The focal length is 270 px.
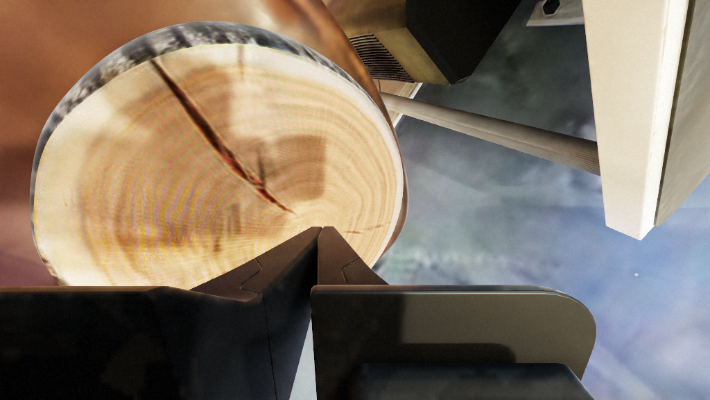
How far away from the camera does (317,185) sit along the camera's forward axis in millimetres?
285

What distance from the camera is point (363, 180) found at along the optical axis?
12.19 inches

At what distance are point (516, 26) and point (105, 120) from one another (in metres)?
0.87

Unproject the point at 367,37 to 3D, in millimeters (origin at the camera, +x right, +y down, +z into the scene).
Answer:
(24, -316, 518)

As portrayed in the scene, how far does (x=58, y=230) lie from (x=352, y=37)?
1.808ft

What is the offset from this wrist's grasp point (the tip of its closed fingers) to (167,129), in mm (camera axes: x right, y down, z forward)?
(-134, -70, 106)

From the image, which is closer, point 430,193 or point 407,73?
point 407,73

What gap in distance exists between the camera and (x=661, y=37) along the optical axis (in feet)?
0.45

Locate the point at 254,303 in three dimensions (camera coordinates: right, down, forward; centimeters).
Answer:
(-1.7, 1.8, 4.5)

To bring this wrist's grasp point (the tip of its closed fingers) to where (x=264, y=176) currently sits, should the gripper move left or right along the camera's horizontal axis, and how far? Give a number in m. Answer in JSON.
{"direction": "left", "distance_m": 0.075}

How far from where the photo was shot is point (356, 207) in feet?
1.06

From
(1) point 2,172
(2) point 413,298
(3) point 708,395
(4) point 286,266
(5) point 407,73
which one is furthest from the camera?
(5) point 407,73

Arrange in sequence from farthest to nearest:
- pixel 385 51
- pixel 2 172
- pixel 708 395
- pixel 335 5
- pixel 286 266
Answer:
pixel 335 5 > pixel 385 51 > pixel 708 395 > pixel 2 172 > pixel 286 266

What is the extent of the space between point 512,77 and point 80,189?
2.594ft

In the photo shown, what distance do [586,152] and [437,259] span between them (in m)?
0.35

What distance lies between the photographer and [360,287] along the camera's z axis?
26mm

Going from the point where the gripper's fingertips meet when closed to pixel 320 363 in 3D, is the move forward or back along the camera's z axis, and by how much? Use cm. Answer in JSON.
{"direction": "back", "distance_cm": 7.3}

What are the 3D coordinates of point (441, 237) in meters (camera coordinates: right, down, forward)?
(0.205, 0.088, 0.631)

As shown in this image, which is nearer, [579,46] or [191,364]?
[191,364]

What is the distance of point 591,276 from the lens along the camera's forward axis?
1.378 ft

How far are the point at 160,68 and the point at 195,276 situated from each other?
0.635 feet

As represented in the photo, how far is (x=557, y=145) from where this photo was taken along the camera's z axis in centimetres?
37.8

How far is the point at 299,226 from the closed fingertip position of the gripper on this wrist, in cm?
20.6

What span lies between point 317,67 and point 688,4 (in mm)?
225

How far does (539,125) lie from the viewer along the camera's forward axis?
0.56 metres

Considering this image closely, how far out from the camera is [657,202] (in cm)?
27.5

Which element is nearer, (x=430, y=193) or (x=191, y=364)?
(x=191, y=364)
